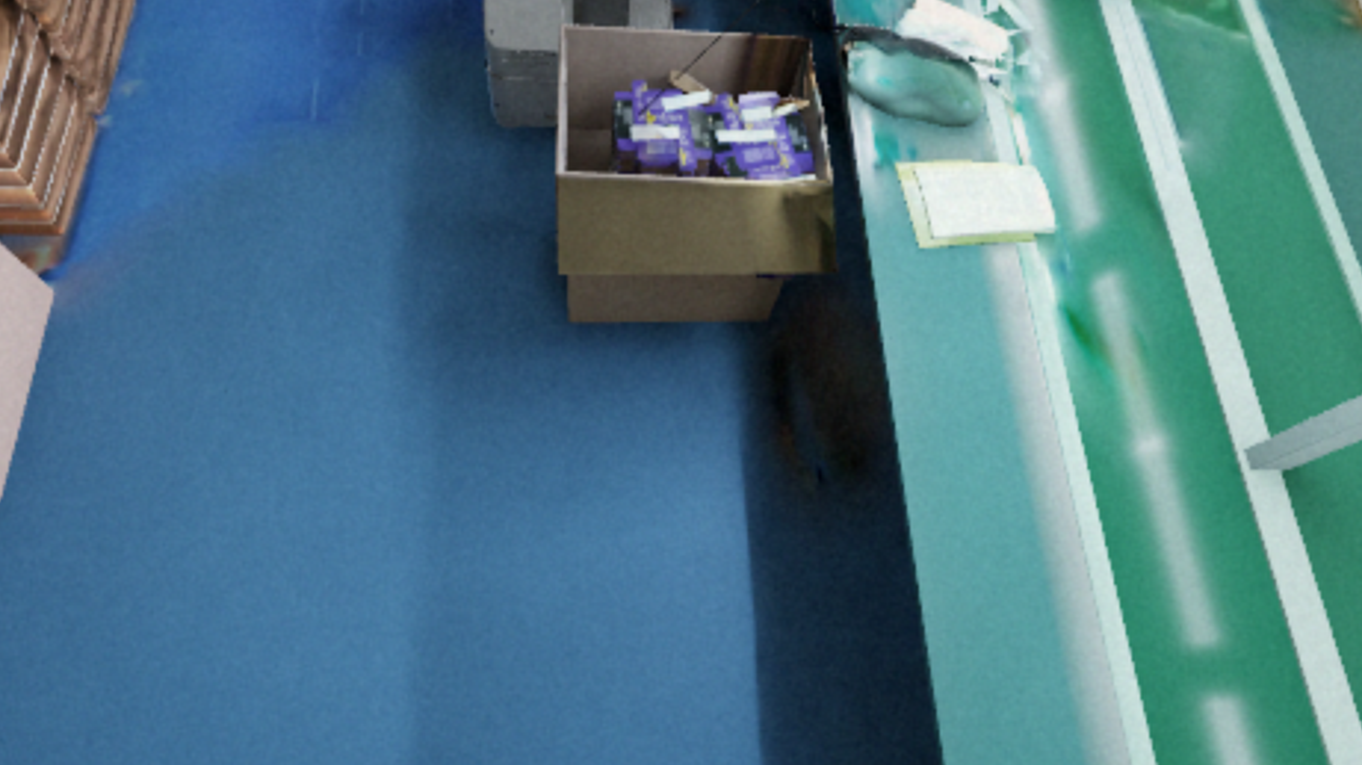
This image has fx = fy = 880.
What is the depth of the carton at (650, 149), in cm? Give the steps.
Physical size ≈ 58.3 cm
Edge pixels: (555, 149), (826, 149)
Size in pixels = 826 − 555 = 271 px
Distance = focal length × physical size / size in pixels = 880 × 58.3 / 271 = 189.3 cm
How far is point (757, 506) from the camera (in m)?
2.188
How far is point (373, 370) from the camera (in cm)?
218.5
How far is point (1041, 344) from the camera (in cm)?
160.5
